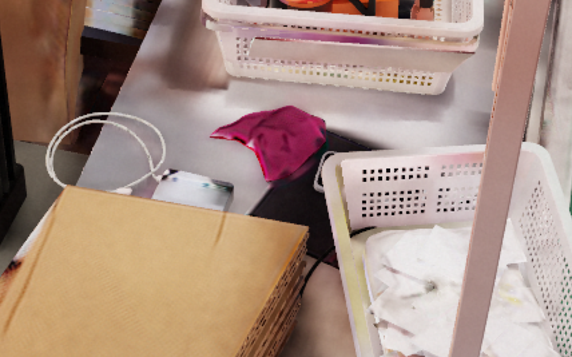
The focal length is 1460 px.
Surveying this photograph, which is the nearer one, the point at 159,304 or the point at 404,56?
the point at 159,304

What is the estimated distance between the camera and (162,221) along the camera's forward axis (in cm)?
177.2

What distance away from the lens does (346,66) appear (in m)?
2.139

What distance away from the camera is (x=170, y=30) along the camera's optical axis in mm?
2251

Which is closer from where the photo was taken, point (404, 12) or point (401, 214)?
point (401, 214)

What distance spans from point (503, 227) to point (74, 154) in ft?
5.617

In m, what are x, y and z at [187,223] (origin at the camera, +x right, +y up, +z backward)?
(-0.119, -0.055, -1.771)

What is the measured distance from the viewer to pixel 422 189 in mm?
1941

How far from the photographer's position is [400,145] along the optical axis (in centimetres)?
208.9

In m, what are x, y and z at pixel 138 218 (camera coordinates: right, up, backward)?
(-0.179, -0.049, -1.774)

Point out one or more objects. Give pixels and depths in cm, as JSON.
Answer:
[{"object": "white scrap basket", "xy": [348, 203], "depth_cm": 193.1}, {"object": "magenta cloth", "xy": [278, 129], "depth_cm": 208.4}]

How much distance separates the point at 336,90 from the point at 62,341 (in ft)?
2.283

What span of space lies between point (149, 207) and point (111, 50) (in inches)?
60.36

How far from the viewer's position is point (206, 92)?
7.054ft

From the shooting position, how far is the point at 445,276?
185.4cm

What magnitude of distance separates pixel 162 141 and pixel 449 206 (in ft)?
1.341

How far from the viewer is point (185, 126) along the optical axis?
2096mm
